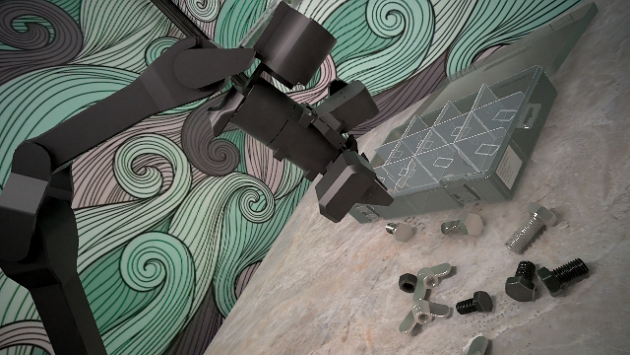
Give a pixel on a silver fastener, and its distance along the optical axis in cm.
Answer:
(425,274), 45.1 cm

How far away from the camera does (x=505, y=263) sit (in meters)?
0.403

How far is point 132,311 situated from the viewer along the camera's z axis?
829 mm

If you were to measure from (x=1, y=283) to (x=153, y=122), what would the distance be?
1.434ft

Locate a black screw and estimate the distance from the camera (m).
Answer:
[567,273], 0.328 m

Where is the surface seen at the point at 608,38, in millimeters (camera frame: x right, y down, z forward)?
(387, -182, 552)

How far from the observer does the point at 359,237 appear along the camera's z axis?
2.229 feet

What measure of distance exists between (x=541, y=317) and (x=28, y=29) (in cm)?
105.9

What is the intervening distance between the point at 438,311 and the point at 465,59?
2.067 ft

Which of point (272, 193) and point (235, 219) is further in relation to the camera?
point (272, 193)

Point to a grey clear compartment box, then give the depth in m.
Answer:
(502, 103), 0.523 m

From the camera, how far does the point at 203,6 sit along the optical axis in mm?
1079

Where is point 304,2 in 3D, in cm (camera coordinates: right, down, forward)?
(-2.4, -39.8, 95.4)

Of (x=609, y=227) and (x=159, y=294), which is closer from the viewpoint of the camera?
(x=609, y=227)

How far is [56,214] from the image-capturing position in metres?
0.452

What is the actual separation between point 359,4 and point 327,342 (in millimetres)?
696

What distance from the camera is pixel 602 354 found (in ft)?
0.920

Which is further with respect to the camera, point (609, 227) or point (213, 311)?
point (213, 311)

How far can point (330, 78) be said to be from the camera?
3.488 ft

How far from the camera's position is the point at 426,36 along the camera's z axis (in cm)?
88.7
